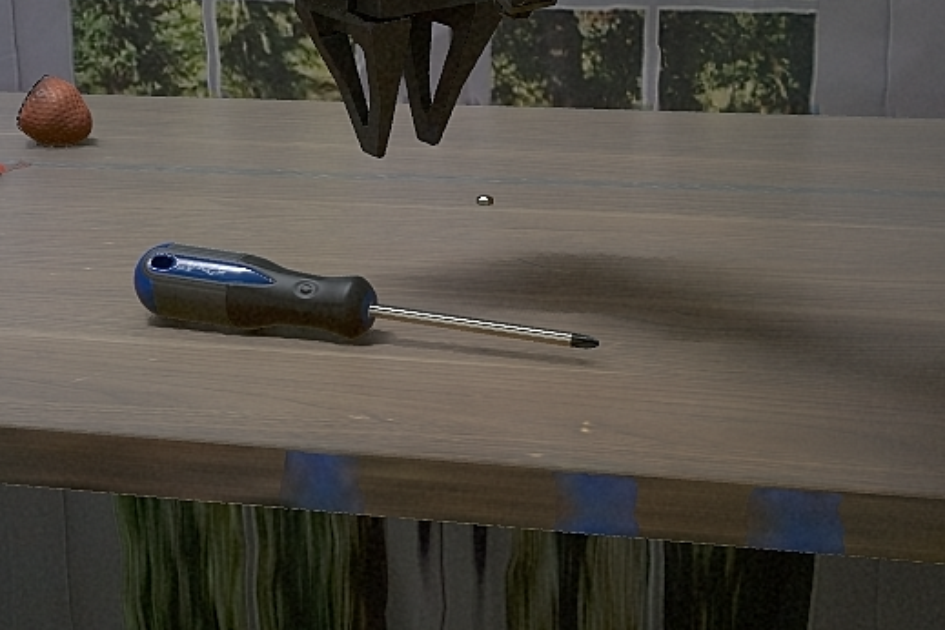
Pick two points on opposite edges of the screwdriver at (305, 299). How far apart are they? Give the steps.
Actual span ~ 20.9 cm
Opposite edges: (135, 275), (598, 341)
Span in the image = sqrt((598 - 135)**2 + (341 - 275)**2) = 468 px
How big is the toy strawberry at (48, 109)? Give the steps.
Actual span ~ 4.8 cm
Opposite edges: (25, 98), (90, 130)
Span in the image = sqrt((90 - 25)**2 + (130 - 98)**2) = 72 px
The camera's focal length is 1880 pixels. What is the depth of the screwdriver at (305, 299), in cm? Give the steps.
Depth = focal length * actual span / span in the image = 1880 * 20.9 / 468 = 84.0 cm
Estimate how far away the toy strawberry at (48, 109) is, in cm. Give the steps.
Depth = focal length * actual span / span in the image = 1880 * 4.8 / 72 = 125.3 cm
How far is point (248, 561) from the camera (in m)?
1.556
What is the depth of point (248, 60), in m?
1.442
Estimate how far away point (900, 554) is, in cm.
63.5
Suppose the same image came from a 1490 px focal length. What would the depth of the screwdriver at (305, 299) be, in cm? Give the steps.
Depth = focal length * actual span / span in the image = 1490 * 20.9 / 468 = 66.5 cm
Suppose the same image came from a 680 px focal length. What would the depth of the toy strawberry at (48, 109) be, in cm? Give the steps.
Depth = focal length * actual span / span in the image = 680 * 4.8 / 72 = 45.3 cm
